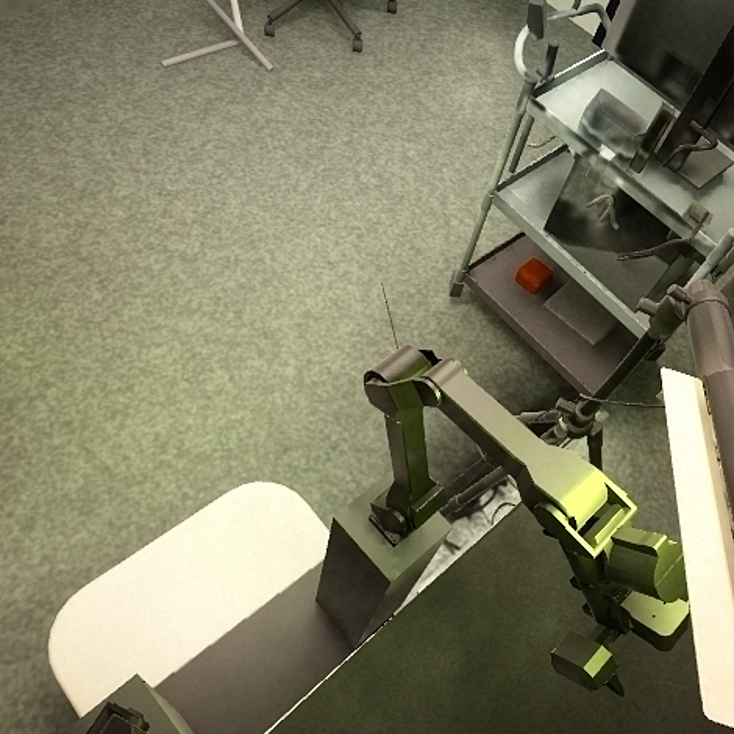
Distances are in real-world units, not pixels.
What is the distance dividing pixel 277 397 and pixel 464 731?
53.83 inches

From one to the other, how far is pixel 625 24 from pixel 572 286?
0.907 metres

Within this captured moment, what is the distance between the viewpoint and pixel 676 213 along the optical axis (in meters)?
1.642

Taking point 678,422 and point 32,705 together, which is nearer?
point 678,422

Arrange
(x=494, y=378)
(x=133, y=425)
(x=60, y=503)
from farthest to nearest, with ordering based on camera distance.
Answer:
(x=494, y=378)
(x=133, y=425)
(x=60, y=503)

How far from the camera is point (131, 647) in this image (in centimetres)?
154.3

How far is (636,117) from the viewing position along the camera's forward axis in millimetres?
1672

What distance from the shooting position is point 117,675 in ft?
4.957

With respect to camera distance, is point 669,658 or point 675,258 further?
point 675,258

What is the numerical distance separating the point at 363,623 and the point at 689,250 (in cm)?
113.3

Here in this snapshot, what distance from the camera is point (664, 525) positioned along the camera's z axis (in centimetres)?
215.3

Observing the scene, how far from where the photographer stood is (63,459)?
2053 mm

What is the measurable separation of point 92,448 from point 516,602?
1.412 metres

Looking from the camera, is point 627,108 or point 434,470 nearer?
point 627,108

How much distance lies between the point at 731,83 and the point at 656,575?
1.273 m

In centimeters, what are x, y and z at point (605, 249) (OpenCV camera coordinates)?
(64.7, -31.9, 193.2)

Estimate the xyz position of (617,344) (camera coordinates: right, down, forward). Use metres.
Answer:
(0.835, -0.074, 2.355)

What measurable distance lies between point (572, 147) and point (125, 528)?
153.8 cm

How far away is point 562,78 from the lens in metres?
1.884

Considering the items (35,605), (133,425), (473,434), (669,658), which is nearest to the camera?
(473,434)

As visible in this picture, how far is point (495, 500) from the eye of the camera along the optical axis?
7.003 ft

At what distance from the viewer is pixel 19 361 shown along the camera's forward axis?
2.200 m

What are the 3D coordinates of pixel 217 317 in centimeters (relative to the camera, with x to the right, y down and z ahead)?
(-48.3, -15.8, 236.4)
